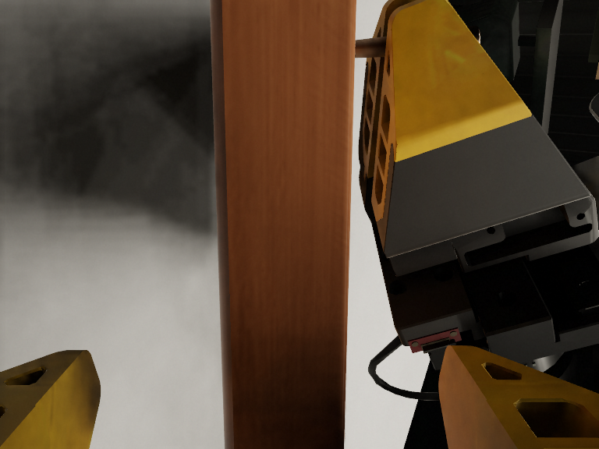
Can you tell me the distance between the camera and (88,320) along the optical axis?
0.671ft

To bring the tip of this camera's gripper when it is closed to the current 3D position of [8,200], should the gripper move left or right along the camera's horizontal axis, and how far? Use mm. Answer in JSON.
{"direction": "left", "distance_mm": 79}

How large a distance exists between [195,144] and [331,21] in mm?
169

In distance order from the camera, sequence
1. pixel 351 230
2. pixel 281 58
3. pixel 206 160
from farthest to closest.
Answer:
pixel 351 230 > pixel 206 160 > pixel 281 58

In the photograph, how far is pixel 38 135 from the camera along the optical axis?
0.173 meters

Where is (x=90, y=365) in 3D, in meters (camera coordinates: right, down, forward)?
(-0.042, 0.028, 0.116)

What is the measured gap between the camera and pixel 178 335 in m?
0.255

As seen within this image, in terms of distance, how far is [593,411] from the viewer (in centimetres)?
9.1

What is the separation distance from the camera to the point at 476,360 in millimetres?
107

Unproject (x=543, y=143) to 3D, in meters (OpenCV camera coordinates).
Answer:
(0.063, -0.021, 0.149)

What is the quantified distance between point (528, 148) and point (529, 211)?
0.069ft

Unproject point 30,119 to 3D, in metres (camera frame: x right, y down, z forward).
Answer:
(-0.079, -0.031, 0.169)

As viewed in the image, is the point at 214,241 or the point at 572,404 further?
the point at 214,241

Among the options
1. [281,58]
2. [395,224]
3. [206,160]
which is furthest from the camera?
[206,160]

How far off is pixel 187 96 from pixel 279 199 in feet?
0.518

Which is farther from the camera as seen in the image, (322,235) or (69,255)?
(69,255)

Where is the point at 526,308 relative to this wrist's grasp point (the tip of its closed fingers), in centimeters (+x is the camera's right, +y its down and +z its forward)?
(7.2, -0.6, 4.9)

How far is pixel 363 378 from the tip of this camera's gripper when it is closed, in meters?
0.428

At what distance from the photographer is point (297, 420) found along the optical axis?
0.325 feet

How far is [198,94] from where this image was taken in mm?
238

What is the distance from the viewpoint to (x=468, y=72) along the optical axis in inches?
5.74

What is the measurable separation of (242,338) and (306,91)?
4.1 centimetres

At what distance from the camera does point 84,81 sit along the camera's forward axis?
0.605 feet

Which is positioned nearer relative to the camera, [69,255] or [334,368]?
[334,368]

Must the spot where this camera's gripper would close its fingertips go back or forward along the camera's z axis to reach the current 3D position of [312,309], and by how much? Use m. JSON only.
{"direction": "back", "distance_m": 0.025}

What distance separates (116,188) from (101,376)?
0.071 meters

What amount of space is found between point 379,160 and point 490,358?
0.080 metres
